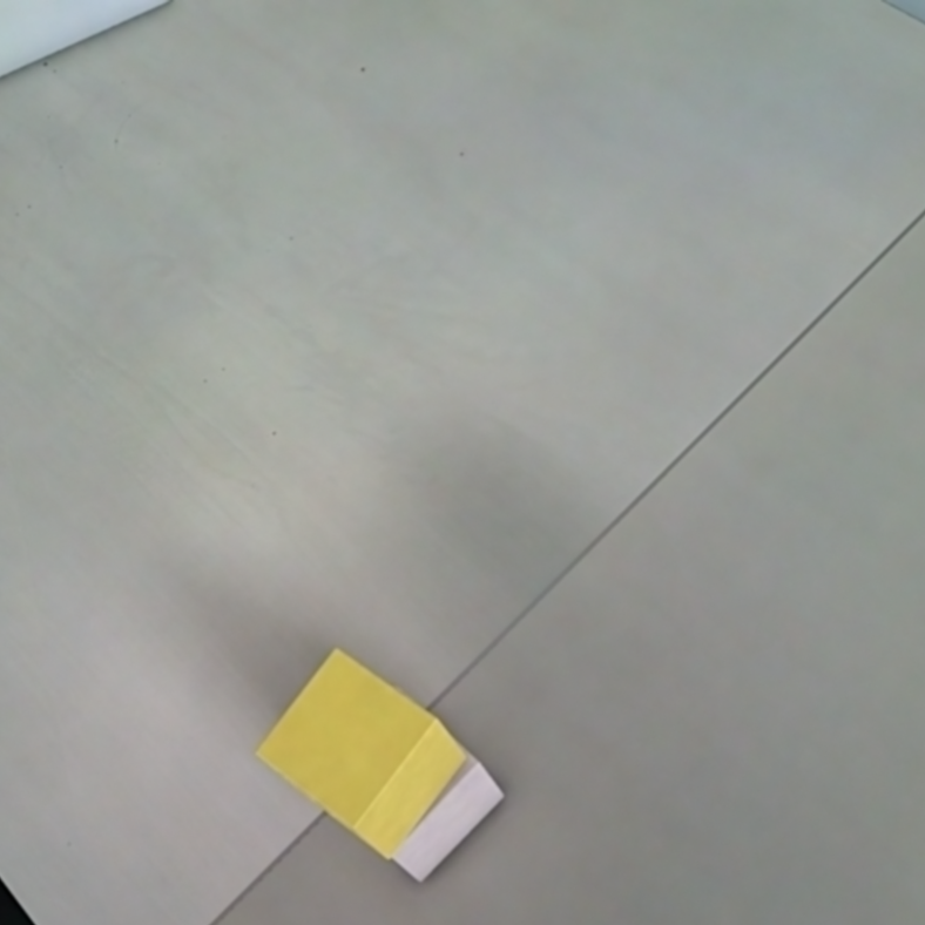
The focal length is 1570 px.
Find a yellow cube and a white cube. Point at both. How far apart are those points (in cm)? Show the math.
Yellow cube: at (355, 718), depth ≈ 69.0 cm
White cube: at (479, 794), depth ≈ 75.3 cm
Difference in the image plane ≈ 7.5 cm
Depth difference = 75.3 - 69.0 = 6.3 cm
Distance = √(difference in the image plane² + depth difference²) = √(7.5² + 6.3²) = 9.8 cm
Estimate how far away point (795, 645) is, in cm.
76.4
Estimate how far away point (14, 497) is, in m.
0.94
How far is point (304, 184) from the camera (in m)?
0.97
